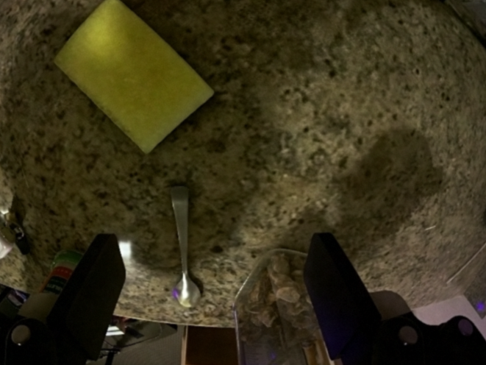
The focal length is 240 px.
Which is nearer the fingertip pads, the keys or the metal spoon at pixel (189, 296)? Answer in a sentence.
The fingertips lie closer to one of the keys and the metal spoon: the metal spoon.
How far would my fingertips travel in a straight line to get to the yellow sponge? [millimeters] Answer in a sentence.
The yellow sponge is located 142 millimetres from the end effector's fingertips.
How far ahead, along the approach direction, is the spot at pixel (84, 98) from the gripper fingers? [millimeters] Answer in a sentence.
Looking down the gripper's axis, the fingertips are behind the spot at pixel (84, 98) by 125 millimetres.
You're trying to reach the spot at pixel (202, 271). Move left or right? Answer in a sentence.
From the hand's current position, the spot at pixel (202, 271) is to the left.
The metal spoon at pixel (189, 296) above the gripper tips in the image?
No.
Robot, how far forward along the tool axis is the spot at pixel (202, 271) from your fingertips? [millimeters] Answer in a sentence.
The axial distance from the jaws to the spot at pixel (202, 271) is 128 millimetres.
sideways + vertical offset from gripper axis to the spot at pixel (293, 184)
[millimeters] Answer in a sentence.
Aligning the claw with the spot at pixel (293, 184) in the gripper frame takes 72 millimetres right and 31 millimetres down.
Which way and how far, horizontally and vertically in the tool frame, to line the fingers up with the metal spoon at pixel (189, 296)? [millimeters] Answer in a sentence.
To line the gripper up with the metal spoon at pixel (189, 296) in its own frame, it should move 31 millimetres left and 162 millimetres down.
